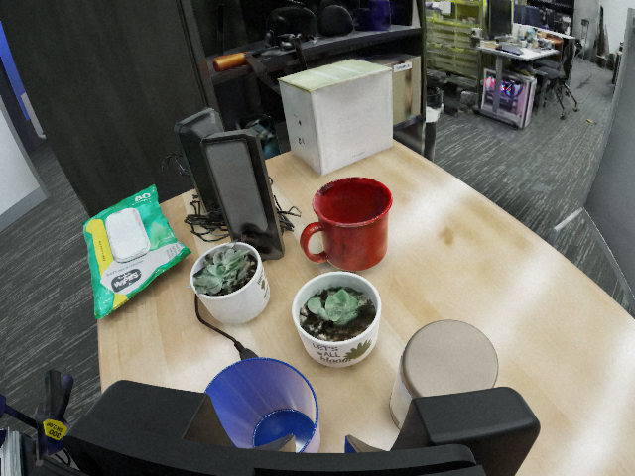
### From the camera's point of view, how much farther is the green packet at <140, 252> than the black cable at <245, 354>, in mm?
Approximately 111 mm.

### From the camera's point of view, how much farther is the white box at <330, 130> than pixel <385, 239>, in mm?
Approximately 128 mm.

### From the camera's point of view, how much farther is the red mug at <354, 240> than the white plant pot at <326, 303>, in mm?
Approximately 49 mm.

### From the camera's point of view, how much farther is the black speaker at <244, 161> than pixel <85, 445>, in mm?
Approximately 294 mm.

